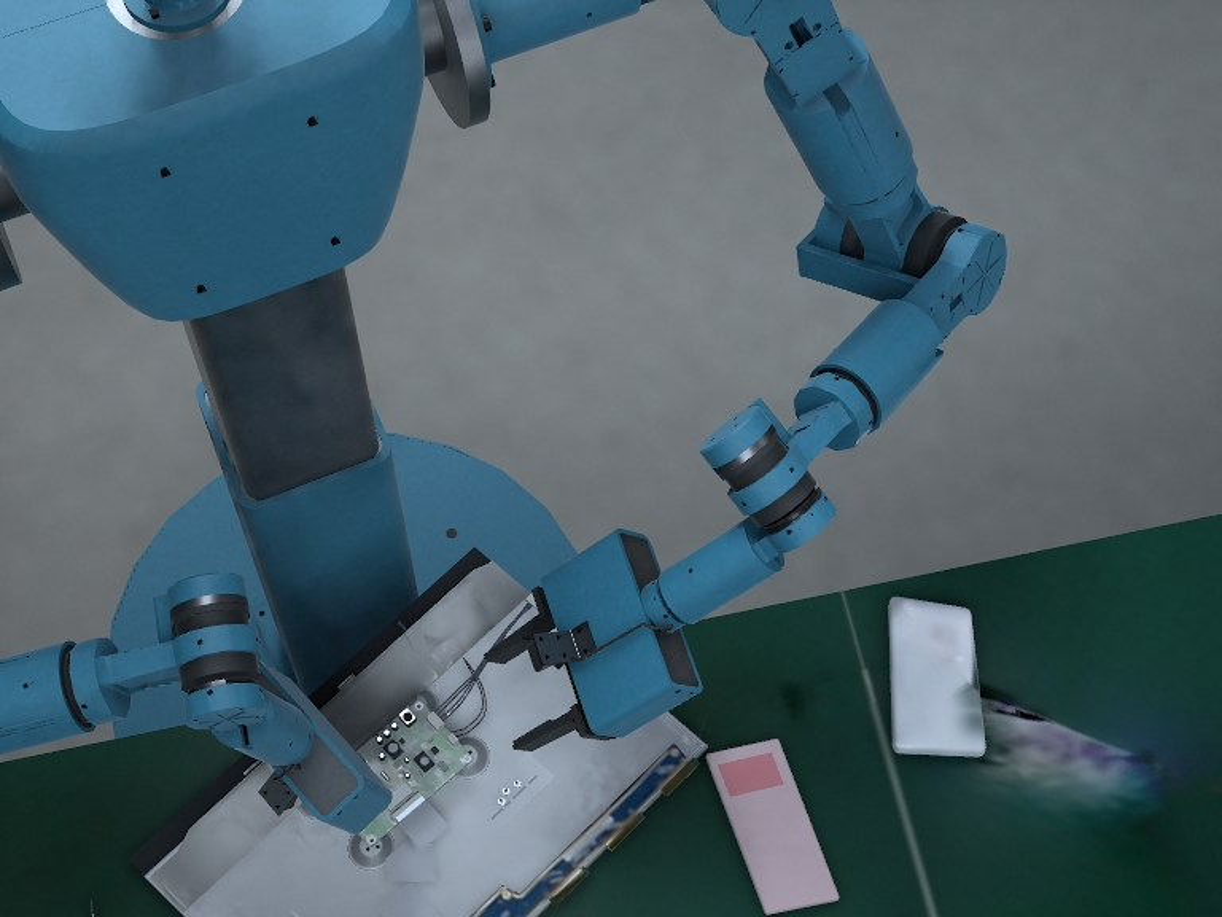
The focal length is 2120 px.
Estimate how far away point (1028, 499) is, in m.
2.796
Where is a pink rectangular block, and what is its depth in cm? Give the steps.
Location: (777, 860)
Endpoints: (741, 746), (802, 907)
Apparent span = sqrt((802 - 741)**2 + (907 - 746)**2) = 172 px
Real span ~ 14.9 cm
Depth = focal length * real span / apparent span = 2120 * 14.9 / 172 = 183.7 cm
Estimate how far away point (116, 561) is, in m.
2.744
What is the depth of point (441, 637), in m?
1.892
